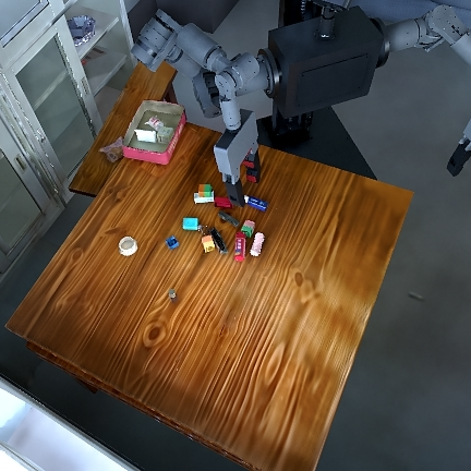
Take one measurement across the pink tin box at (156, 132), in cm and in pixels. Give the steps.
True span ≈ 20.1 cm
Opposite edges: (130, 121), (177, 141)
Span in the image = √((177 − 130)² + (141 − 121)²) = 51 px
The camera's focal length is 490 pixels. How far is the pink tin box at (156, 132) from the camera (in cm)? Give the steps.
Depth = focal length × true span ÷ span in the image = 490 × 20.1 ÷ 51 = 193.1 cm
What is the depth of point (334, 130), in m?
2.232
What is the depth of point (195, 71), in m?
1.552
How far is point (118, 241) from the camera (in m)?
1.663
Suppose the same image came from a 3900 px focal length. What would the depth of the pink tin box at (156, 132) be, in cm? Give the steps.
Depth = focal length × true span ÷ span in the image = 3900 × 20.1 ÷ 51 = 1537.1 cm
